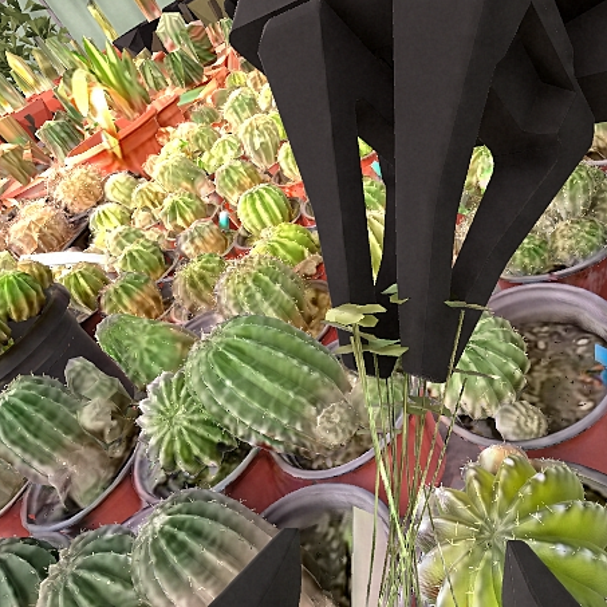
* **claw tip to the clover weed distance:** 39 millimetres.
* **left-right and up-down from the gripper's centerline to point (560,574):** Right 54 millimetres, down 72 millimetres.
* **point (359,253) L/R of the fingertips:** Left.
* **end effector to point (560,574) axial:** 67 millimetres.
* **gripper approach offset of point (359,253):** 33 millimetres.
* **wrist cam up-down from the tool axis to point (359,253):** Up 49 millimetres.
